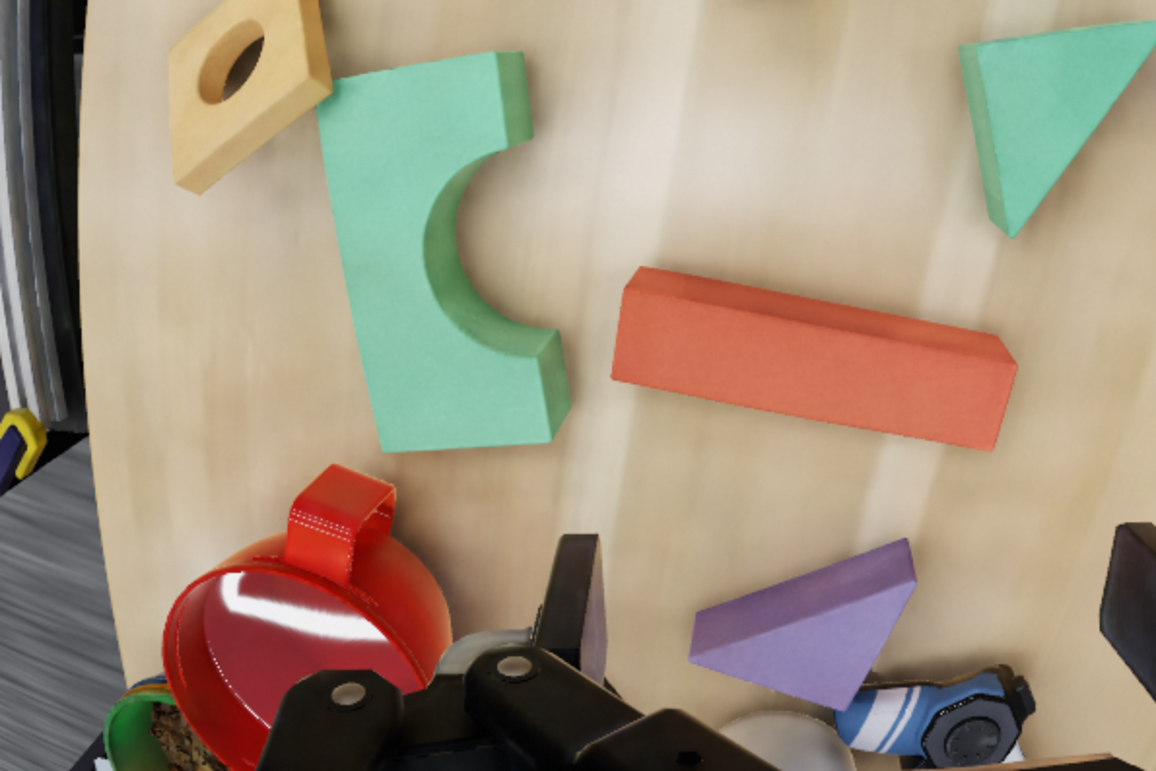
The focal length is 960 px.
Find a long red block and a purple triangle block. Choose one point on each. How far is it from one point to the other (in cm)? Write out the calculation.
Long red block: pixel (748, 331), depth ≈ 34.6 cm
Purple triangle block: pixel (801, 618), depth ≈ 39.4 cm
Offset in the image plane ≈ 11.7 cm
Depth offset = 39.4 - 34.6 = 4.8 cm
Distance = sqrt(offset in the image plane^2 + depth offset^2) = sqrt(11.7^2 + 4.8^2) = 12.6 cm
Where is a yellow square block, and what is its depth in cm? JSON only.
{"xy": [286, 98], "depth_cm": 30.6}
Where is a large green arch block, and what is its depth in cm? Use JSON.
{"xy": [430, 133], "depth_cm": 32.6}
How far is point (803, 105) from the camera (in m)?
0.350
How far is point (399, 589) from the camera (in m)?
0.390
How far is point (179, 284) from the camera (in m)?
0.396
